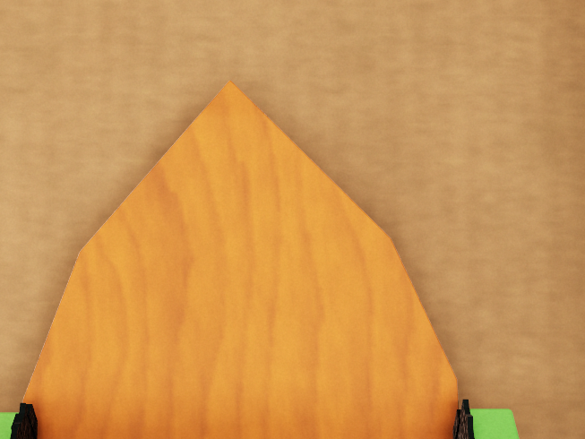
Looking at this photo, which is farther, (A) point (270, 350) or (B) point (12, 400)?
(B) point (12, 400)

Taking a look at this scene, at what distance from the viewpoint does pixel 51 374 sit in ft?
0.41

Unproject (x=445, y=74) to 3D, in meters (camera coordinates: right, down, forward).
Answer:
(0.029, -0.028, 0.155)

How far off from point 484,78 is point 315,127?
0.110 feet

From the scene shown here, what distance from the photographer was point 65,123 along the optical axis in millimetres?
155

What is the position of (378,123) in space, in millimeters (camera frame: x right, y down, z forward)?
(16, -18, 155)

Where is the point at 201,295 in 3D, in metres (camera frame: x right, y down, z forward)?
(-0.014, 0.012, 0.125)

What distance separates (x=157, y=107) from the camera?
15.5cm

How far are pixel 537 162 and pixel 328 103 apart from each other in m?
0.04

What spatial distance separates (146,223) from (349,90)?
2.01 inches

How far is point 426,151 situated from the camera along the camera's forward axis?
0.15 meters

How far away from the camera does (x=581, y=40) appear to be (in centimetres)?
15.5

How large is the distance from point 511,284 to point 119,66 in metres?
0.09

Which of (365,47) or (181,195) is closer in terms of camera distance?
(181,195)

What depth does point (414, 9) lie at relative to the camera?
15.6 cm

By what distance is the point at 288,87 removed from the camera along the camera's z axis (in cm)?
15.5

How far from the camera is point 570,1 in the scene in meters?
0.16

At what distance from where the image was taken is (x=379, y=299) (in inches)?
4.94

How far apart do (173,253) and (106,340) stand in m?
0.02

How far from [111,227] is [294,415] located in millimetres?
40

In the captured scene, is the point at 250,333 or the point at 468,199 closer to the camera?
the point at 250,333
